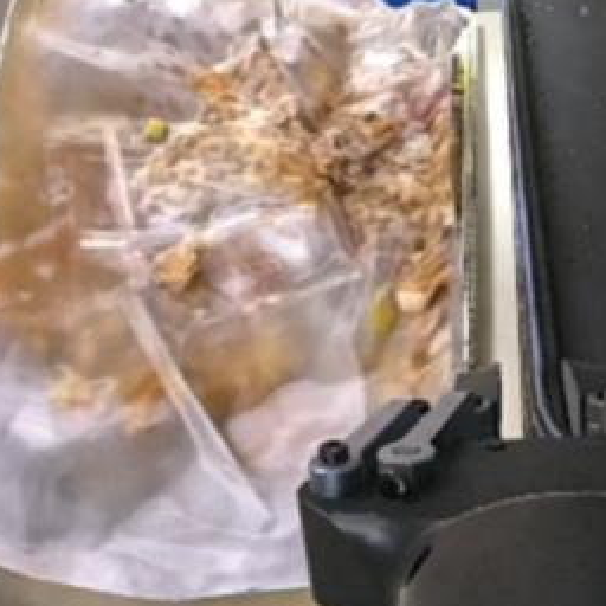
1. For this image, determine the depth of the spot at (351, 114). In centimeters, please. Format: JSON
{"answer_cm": 54.9}
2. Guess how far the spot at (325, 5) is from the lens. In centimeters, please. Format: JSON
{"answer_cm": 62.2}
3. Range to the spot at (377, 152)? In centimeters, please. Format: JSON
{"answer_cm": 50.7}
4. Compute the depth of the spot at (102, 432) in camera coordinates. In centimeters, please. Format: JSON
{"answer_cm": 34.8}
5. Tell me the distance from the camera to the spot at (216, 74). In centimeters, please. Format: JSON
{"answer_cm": 54.0}
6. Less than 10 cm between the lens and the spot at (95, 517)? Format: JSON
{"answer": false}
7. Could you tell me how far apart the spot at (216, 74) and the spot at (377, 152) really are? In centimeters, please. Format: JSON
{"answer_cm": 15.4}
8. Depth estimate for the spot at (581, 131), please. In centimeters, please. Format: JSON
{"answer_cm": 35.6}
